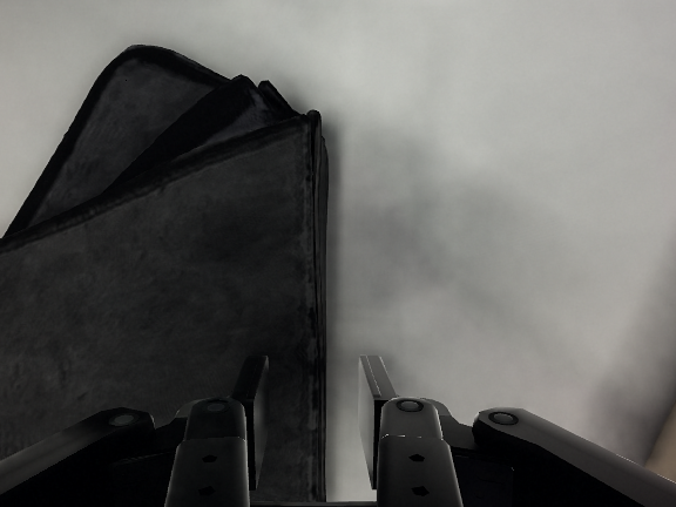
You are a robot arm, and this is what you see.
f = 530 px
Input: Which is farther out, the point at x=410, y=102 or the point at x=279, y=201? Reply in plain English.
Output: Looks like the point at x=410, y=102.
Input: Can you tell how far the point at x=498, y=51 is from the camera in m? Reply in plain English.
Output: The camera is 0.238 m from the point at x=498, y=51.
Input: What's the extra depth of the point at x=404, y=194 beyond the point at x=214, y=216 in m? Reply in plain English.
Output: The point at x=404, y=194 is farther by 0.037 m.
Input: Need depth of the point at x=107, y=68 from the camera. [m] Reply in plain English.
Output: Roughly 0.226 m.
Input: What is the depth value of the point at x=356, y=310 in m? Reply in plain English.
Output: About 0.213 m from the camera.
